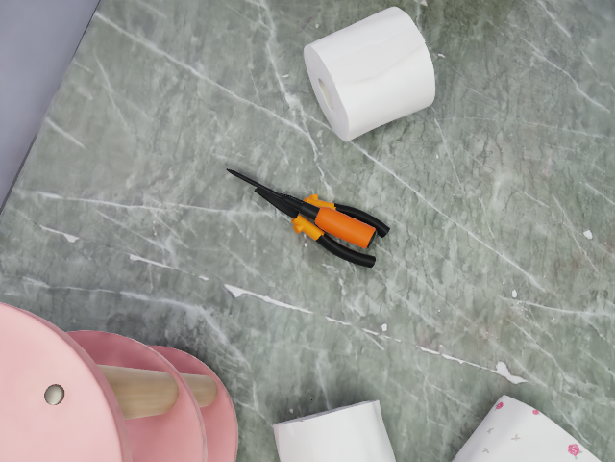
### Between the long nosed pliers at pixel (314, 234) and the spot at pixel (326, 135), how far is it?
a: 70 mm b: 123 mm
b

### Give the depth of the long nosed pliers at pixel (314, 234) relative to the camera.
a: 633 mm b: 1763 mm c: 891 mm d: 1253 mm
a

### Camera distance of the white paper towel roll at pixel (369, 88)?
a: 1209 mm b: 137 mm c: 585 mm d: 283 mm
c

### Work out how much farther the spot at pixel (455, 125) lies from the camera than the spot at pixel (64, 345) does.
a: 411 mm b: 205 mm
a

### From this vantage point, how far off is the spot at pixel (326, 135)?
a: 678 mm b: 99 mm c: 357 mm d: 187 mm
a

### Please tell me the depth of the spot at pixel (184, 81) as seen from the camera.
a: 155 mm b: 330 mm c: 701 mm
c

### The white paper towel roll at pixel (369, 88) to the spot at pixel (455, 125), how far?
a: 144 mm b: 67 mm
a

